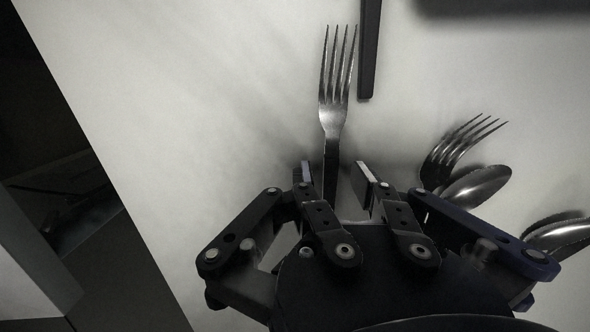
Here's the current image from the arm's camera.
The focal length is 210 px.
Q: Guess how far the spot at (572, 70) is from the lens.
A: About 13.8 cm.
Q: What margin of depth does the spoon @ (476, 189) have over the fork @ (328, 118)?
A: About 2.3 cm.
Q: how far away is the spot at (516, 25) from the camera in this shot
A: About 12.8 cm.
